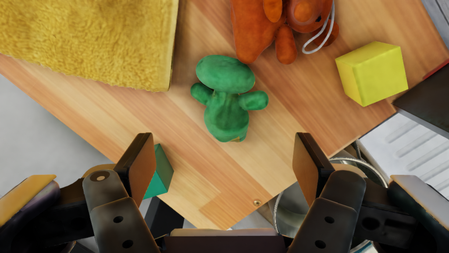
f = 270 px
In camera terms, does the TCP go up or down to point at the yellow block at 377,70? Up.
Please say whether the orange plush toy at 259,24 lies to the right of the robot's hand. Yes.
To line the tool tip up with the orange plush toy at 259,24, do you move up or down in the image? Up.
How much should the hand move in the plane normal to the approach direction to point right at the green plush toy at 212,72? 7 millimetres left, 33 millimetres up.
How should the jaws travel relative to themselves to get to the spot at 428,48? 145 millimetres right, 44 millimetres up, 63 millimetres forward.
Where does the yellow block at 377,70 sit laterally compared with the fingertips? 95 millimetres right.
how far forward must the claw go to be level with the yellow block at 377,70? 33 millimetres.
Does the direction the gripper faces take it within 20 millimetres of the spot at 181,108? No.
